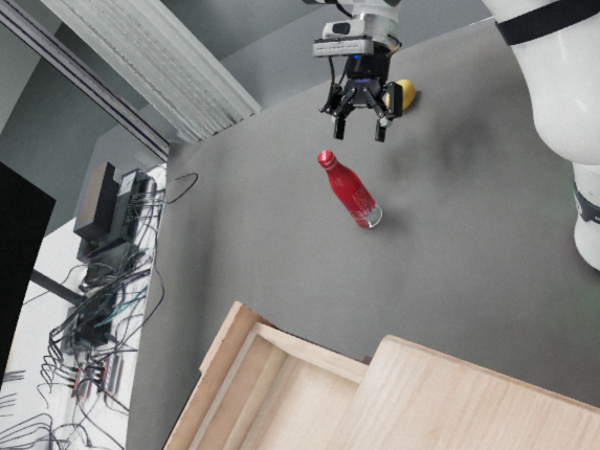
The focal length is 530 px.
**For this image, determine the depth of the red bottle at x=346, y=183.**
35.0in

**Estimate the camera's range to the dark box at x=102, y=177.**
58.4in

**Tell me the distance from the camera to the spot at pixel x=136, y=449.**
38.5in

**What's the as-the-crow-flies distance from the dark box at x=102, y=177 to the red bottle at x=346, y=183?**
35.0in

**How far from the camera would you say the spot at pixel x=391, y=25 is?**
34.6in

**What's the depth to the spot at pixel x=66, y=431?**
45.8in

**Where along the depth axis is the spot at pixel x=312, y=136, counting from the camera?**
48.1in

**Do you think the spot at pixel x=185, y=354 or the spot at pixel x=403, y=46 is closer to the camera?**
The spot at pixel x=185, y=354

